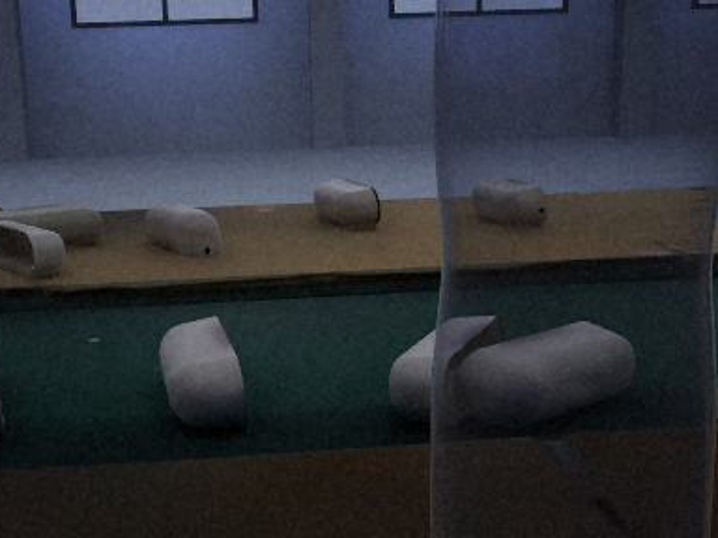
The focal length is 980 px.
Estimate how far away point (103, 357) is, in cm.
62.7
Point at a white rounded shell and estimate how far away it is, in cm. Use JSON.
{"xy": [43, 251], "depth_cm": 76.0}
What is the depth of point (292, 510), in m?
0.36
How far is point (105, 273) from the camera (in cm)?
77.8
